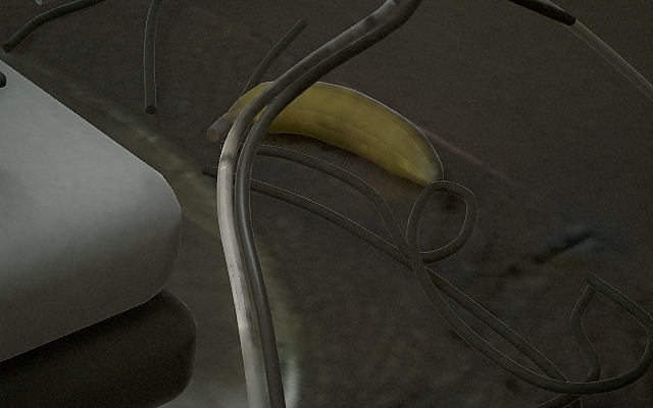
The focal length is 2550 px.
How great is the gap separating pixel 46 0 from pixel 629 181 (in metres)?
0.66

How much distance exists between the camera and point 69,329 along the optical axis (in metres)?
1.38

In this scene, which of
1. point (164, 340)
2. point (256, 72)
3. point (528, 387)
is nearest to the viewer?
point (164, 340)

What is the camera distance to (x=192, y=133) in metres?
1.80

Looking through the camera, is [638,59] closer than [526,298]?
No

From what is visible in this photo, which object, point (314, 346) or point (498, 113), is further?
point (498, 113)

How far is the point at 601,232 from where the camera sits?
5.779 feet

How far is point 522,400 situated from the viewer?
1584mm

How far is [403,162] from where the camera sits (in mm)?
1758

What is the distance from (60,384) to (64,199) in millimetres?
102

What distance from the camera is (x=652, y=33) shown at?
2021mm

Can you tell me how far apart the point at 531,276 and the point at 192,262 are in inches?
8.96

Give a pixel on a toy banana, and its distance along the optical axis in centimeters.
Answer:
[358, 111], 178.1 centimeters

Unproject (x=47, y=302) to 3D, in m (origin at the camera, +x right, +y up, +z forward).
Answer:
(-0.147, -0.052, 1.343)

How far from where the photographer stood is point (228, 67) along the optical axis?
6.182 ft

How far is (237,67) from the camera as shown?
1.89 meters

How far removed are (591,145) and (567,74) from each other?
102 mm

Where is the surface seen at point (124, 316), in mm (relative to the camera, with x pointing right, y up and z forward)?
(-112, -63, 1421)
